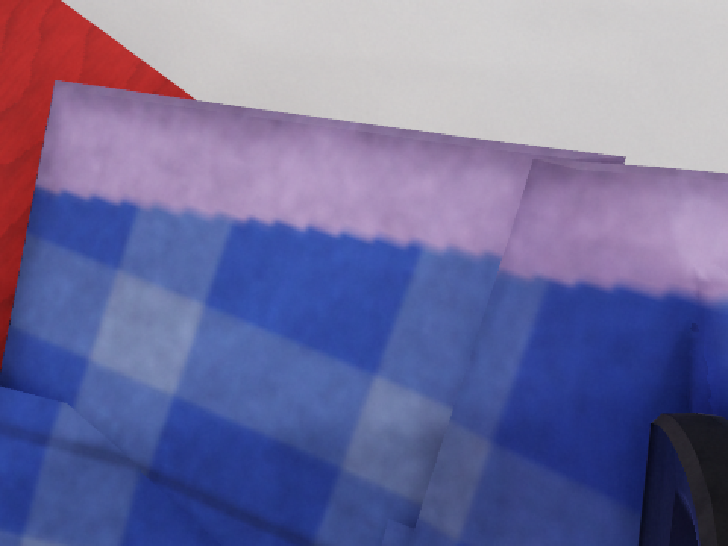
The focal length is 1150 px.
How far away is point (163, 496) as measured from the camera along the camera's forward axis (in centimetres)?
16.6

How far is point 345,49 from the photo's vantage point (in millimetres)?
312

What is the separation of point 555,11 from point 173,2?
10.9 cm

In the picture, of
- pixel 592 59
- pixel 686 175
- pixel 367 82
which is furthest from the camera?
pixel 592 59

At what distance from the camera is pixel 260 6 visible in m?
0.309

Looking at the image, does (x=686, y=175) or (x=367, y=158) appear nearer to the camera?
(x=686, y=175)

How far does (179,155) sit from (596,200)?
5.9 cm

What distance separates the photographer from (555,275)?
0.140m

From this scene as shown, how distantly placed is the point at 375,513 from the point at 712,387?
0.056 metres

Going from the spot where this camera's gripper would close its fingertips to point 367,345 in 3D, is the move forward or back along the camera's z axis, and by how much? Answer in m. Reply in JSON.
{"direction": "forward", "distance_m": 0.037}

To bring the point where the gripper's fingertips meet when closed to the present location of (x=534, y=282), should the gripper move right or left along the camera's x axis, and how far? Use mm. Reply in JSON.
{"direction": "left", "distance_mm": 21}

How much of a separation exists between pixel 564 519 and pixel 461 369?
2.4cm

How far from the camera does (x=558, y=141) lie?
0.321 meters

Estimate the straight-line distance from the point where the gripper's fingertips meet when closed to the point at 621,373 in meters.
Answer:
0.020

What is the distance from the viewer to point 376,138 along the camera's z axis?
15.4 cm

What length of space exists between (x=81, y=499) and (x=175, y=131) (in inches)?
2.16

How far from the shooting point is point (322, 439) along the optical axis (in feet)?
0.523

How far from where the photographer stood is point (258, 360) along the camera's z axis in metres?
0.161

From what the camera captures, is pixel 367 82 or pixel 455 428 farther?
pixel 367 82

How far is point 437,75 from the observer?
0.317 m

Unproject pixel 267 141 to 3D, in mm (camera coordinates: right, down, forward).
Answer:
(-13, -18, 158)

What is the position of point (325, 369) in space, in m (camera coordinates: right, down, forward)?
(-0.005, 0.013, 0.158)

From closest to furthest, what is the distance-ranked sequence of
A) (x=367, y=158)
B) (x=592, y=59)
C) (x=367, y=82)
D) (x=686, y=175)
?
(x=686, y=175) < (x=367, y=158) < (x=367, y=82) < (x=592, y=59)

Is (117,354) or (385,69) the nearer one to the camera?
(117,354)

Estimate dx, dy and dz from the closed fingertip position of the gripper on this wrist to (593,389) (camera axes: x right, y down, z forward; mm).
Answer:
(-15, -8, 16)

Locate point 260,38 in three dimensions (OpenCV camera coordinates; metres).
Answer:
(-0.028, -0.063, 0.306)

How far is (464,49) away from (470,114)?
20mm
